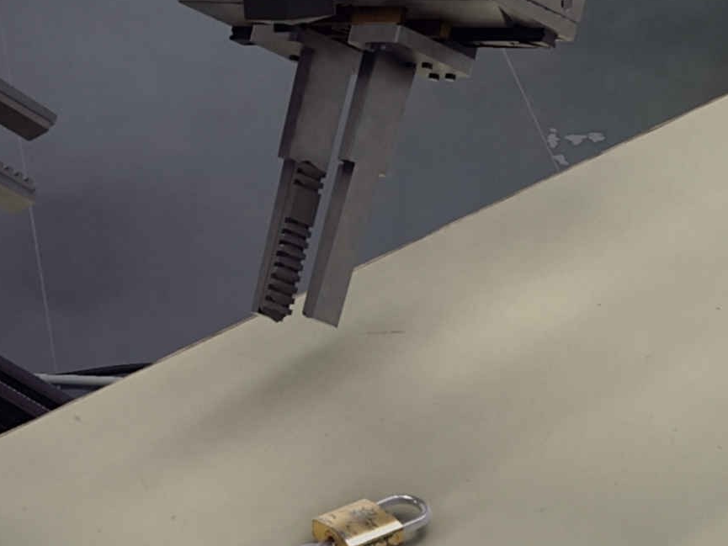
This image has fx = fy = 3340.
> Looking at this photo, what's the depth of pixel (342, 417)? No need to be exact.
128 cm
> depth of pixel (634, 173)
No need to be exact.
146 cm
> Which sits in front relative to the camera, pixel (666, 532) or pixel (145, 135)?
pixel (666, 532)
